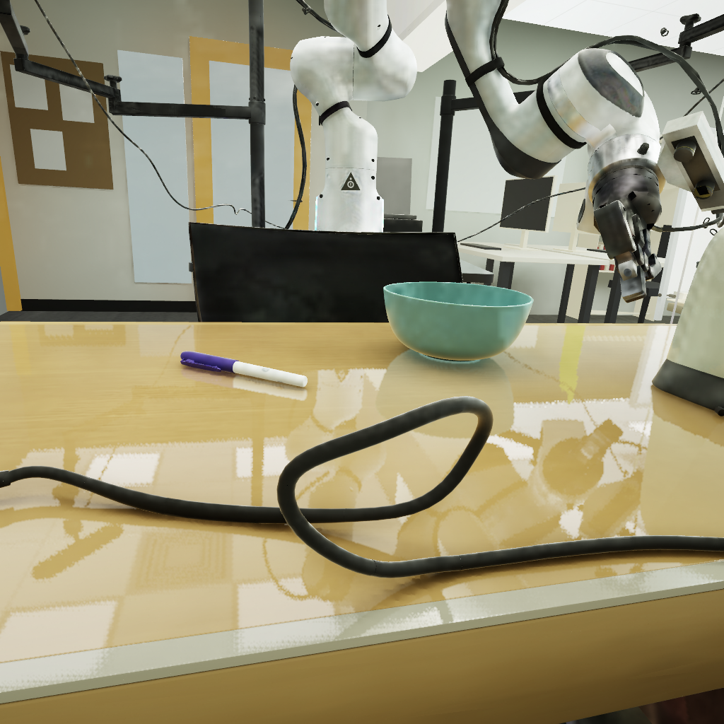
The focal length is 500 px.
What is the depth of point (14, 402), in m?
0.386
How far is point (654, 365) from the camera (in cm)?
59.5
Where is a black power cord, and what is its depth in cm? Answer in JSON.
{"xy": [347, 443], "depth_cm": 16.5}
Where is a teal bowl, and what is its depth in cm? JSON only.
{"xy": [497, 322], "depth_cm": 50.9}
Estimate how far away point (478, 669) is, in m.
0.214
